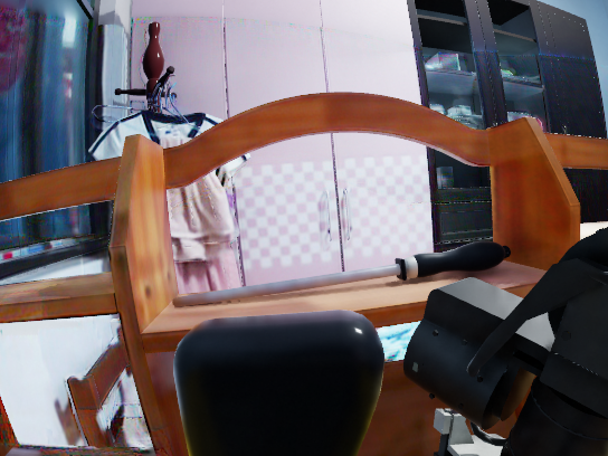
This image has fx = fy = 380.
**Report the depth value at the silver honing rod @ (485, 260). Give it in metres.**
Somewhere near 0.319 m.

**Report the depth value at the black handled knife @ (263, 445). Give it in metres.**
Somewhere near 0.051 m.

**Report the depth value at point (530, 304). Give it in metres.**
Somewhere near 0.123 m.

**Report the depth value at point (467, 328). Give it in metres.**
Somewhere near 0.179 m.

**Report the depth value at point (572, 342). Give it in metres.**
Somewhere near 0.107 m.

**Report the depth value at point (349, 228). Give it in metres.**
Somewhere near 1.518 m.

